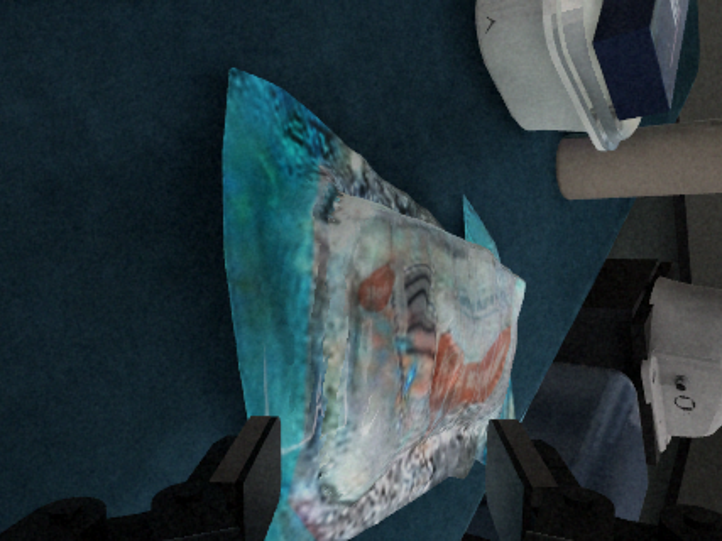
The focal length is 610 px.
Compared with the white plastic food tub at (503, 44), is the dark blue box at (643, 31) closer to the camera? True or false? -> True
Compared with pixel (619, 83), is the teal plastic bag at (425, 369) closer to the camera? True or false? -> True
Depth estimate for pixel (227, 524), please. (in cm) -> 9.9 centimeters
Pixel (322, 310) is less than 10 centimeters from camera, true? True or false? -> False
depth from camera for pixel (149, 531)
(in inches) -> 4.2 inches
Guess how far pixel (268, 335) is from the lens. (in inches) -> 8.1 inches
